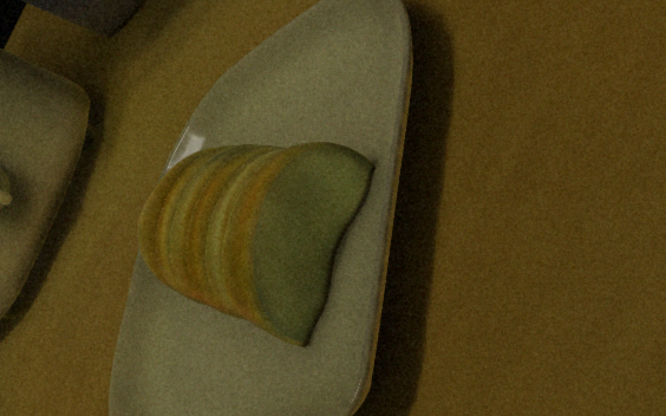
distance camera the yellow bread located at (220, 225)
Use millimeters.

Close to 295 millimeters.

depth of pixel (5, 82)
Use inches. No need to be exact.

Maybe 20 inches.

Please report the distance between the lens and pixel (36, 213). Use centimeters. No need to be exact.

That's 50 centimeters.

